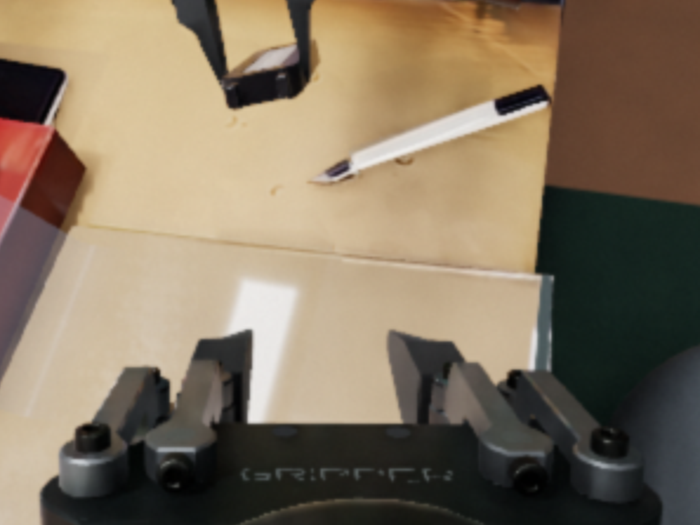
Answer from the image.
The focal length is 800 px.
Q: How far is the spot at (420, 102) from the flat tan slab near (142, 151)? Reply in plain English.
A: approx 0.183 m
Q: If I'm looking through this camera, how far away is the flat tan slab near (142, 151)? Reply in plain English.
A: 0.512 m or so.
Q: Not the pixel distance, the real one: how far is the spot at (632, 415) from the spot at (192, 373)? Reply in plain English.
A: It comes to 0.862 m.
